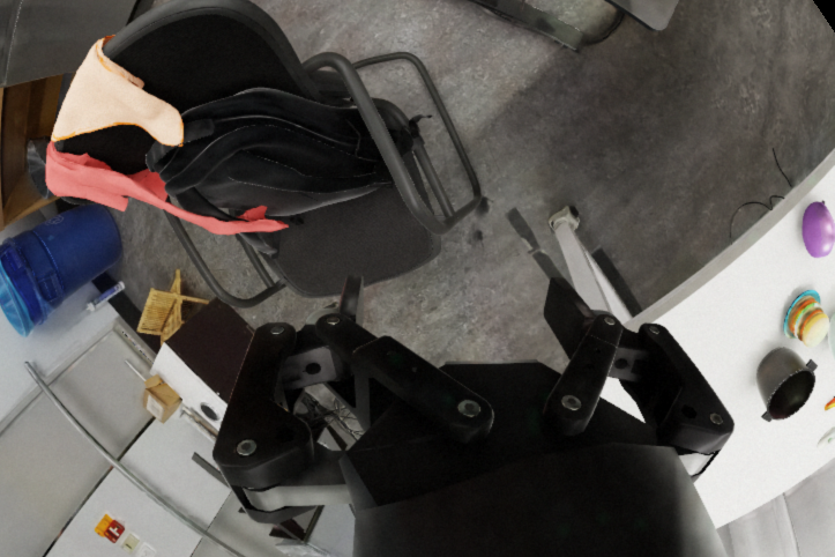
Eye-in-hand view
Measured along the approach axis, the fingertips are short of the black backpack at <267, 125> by 33.1 cm.
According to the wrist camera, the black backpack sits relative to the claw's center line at 7.6 cm up.
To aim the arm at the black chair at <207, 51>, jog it 27.1 cm left and 19.0 cm up.
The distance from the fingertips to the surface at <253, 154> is 42.7 cm.
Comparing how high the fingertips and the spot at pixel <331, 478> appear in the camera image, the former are higher.
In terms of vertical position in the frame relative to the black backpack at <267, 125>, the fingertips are further down.
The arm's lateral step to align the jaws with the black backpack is 20.4 cm left.
